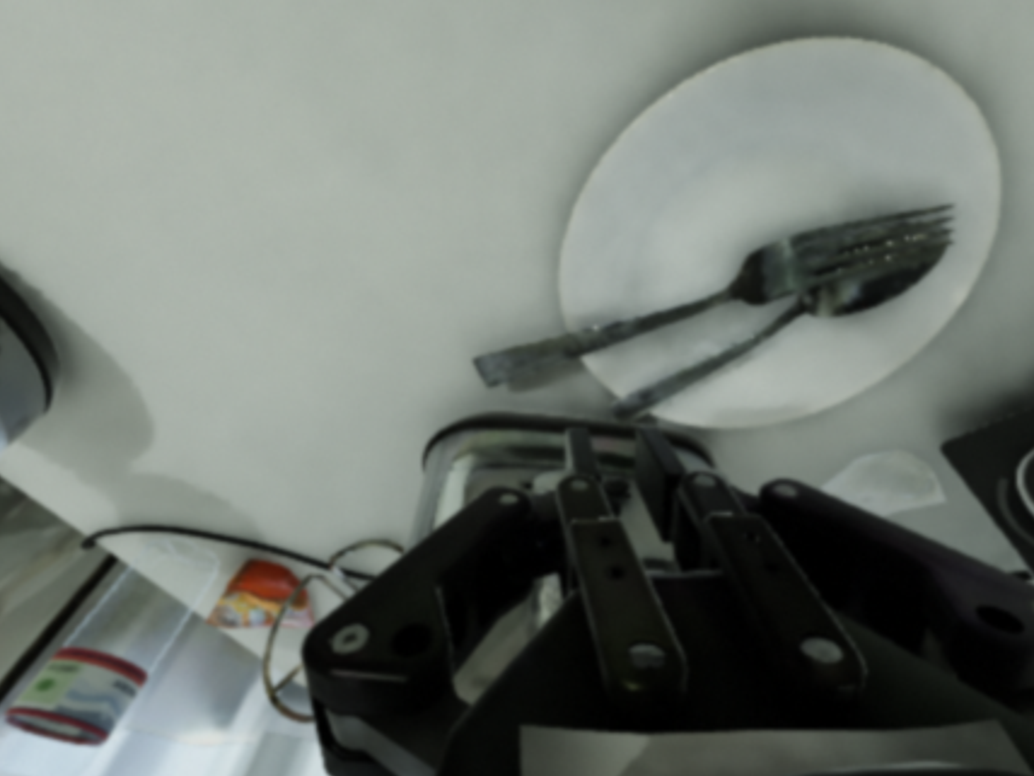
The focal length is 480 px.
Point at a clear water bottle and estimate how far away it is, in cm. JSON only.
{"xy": [64, 726], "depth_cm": 31.4}
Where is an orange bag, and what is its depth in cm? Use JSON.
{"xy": [235, 607], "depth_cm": 45.1}
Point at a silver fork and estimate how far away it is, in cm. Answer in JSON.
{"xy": [762, 274], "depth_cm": 20.7}
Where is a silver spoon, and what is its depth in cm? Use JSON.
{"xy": [822, 296], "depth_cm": 21.7}
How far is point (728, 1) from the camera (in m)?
0.162
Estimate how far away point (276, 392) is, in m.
0.298
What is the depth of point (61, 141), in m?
0.213
